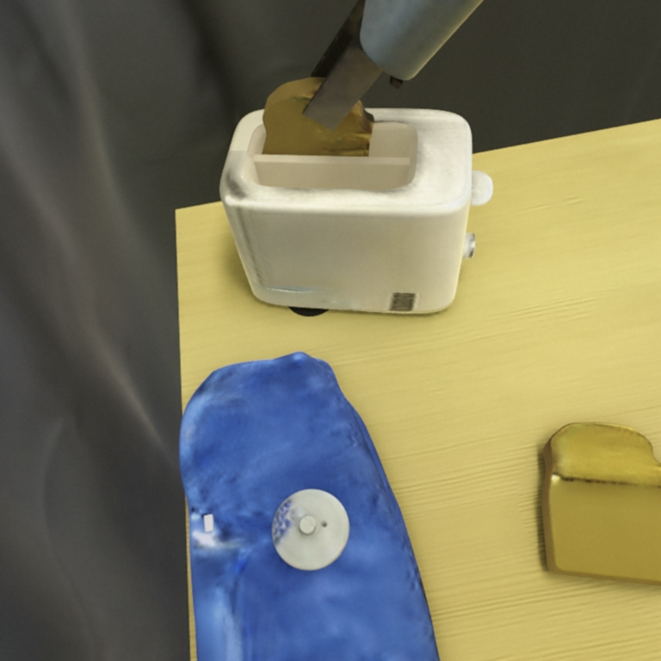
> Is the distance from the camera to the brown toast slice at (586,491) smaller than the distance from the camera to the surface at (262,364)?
yes
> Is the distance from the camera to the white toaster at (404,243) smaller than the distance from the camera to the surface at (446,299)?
yes
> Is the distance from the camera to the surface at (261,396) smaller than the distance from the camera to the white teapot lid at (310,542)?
no
